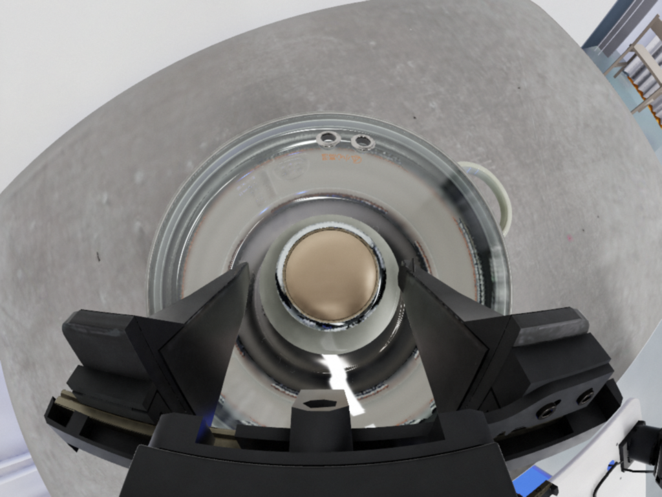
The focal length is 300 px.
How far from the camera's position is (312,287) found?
11.6 cm

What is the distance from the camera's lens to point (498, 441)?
57mm

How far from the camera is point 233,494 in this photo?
28mm

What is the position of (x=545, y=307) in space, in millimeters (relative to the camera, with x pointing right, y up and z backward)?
(265, -73, -301)

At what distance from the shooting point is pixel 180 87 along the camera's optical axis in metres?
0.370

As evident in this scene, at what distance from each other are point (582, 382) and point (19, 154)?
2.357 ft

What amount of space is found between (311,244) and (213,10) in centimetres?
45.4

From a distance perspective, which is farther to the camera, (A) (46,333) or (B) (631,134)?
(B) (631,134)

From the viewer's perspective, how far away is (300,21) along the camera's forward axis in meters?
0.401

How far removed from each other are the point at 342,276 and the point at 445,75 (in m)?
0.409

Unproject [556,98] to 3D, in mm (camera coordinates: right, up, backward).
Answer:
(397, 265, -378)

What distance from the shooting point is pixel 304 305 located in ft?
0.379

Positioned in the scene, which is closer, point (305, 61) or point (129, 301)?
point (129, 301)

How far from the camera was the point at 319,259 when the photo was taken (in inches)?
4.64

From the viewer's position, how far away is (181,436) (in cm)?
3.5

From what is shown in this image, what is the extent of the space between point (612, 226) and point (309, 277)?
1.647 ft

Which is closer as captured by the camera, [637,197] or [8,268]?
[8,268]
